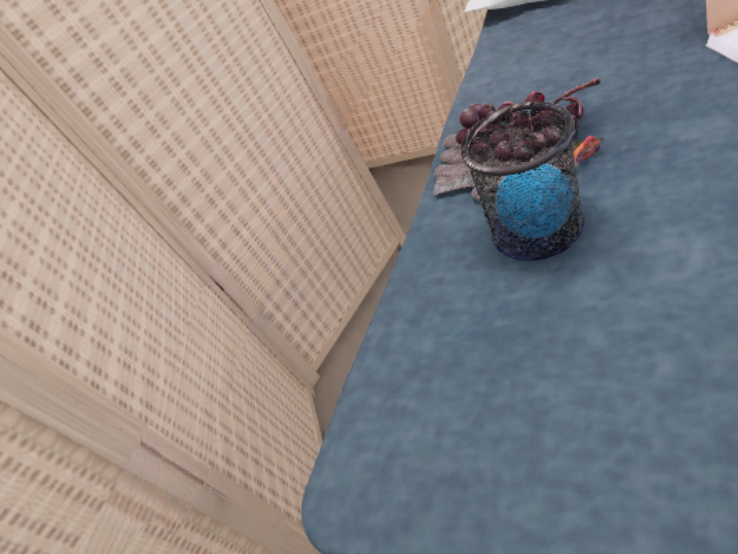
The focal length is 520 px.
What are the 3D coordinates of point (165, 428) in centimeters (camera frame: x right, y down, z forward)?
(-26.9, 20.0, 69.4)

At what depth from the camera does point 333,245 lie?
1.397m

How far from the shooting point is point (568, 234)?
419 mm

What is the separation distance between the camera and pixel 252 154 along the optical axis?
3.761 ft

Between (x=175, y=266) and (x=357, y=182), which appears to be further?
(x=357, y=182)

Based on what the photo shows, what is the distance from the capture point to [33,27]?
0.805 metres

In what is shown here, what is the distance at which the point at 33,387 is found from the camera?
0.526 metres

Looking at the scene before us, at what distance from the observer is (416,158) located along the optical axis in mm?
1945

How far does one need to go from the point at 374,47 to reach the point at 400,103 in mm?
203

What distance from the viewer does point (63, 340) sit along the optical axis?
0.597m

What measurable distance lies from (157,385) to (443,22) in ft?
4.384

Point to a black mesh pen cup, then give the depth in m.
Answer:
(572, 231), 0.421 m

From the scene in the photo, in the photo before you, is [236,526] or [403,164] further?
[403,164]

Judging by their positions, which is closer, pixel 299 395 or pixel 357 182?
pixel 299 395

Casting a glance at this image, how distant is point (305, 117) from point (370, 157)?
726 millimetres

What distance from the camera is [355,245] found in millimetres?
1469

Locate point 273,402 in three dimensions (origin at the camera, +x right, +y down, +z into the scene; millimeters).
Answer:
(-202, 265, 1104)

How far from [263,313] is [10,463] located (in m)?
0.738
